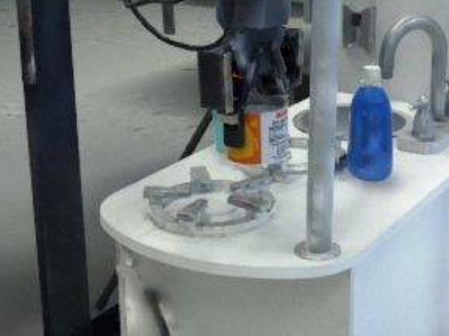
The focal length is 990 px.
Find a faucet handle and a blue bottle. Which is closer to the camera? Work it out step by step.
Faucet handle: at (423, 130), depth ≈ 122.6 cm
Blue bottle: at (368, 136), depth ≈ 110.0 cm
Depths: 110.0 < 122.6
Answer: blue bottle
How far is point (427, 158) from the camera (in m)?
1.203
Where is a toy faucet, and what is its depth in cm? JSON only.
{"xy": [438, 64], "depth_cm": 125.3}
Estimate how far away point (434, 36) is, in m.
1.240
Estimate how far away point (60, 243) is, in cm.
136.5
